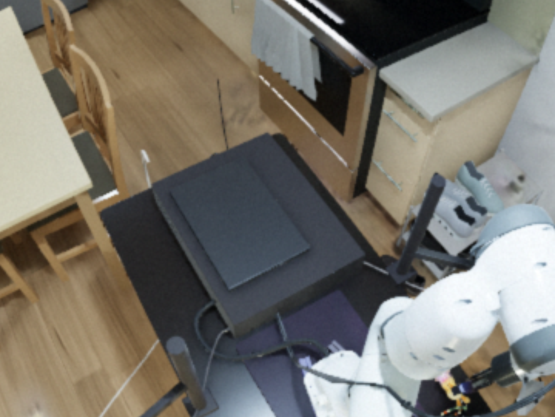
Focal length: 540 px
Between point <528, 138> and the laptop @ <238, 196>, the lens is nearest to the laptop @ <238, 196>.
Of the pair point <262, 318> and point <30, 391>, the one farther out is point <30, 391>.
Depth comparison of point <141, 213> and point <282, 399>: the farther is point <141, 213>.
